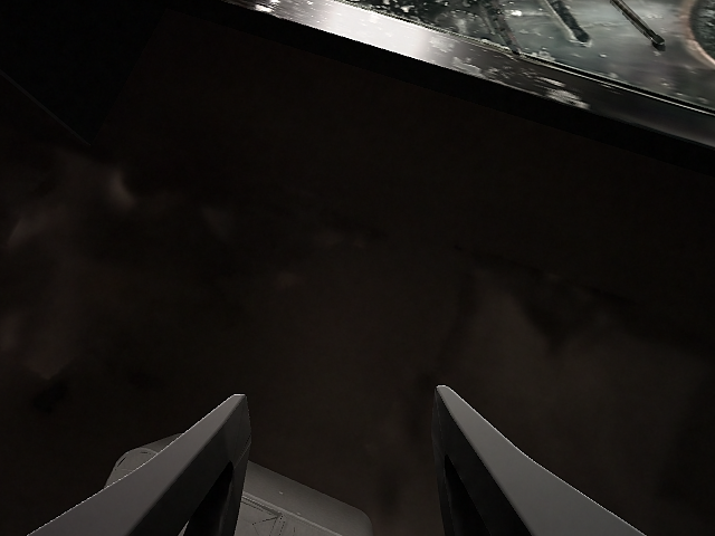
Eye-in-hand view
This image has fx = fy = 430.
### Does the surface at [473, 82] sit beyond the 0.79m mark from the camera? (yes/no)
no

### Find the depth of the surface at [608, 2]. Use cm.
The camera is 38.4cm from the surface at [608, 2].

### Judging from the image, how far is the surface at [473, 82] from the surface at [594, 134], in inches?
My estimate is 4.7in.

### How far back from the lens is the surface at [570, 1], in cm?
Around 38.4cm.

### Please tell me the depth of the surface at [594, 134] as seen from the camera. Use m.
0.384m.

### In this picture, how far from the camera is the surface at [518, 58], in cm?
Approximately 37.3cm.

